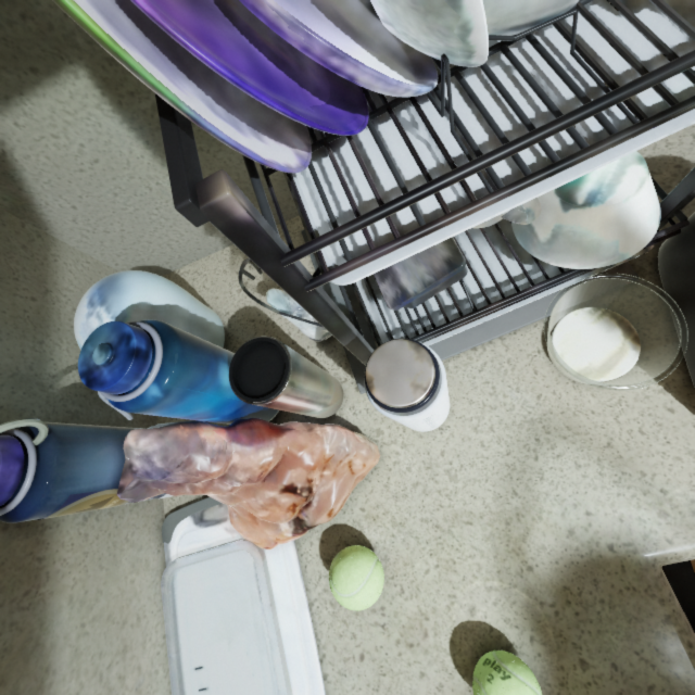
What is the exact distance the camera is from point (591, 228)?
36.6 cm

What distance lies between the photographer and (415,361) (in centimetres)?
29.3

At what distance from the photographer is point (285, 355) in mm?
362

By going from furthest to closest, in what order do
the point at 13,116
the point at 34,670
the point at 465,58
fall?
the point at 13,116
the point at 34,670
the point at 465,58

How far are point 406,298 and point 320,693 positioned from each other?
483 millimetres

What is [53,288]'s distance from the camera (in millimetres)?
516

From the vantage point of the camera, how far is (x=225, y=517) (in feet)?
1.725

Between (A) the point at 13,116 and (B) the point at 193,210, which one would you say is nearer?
(B) the point at 193,210

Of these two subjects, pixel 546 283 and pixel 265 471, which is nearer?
pixel 546 283

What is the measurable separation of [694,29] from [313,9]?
9.05 inches

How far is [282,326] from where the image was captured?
0.594 metres

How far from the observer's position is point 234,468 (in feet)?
1.412

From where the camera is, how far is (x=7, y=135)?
1.330 ft

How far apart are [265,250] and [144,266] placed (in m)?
0.569

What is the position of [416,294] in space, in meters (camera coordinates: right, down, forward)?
(0.077, -0.058, 0.403)

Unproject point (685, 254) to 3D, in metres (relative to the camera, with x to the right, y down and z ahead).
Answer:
(0.374, -0.103, 0.401)

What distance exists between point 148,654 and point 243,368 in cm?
40.5
